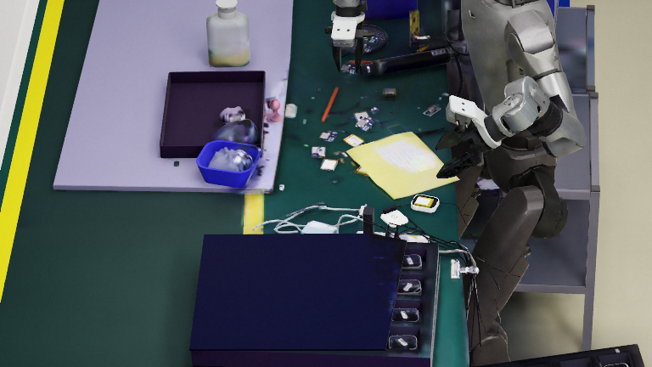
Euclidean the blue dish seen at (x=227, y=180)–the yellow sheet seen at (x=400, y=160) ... 0.34 m
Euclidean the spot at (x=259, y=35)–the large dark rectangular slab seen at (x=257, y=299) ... 1.02 m
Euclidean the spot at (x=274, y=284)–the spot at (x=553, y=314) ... 1.44 m
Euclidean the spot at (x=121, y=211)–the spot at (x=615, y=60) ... 2.29 m
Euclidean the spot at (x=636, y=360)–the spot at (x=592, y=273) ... 0.71 m
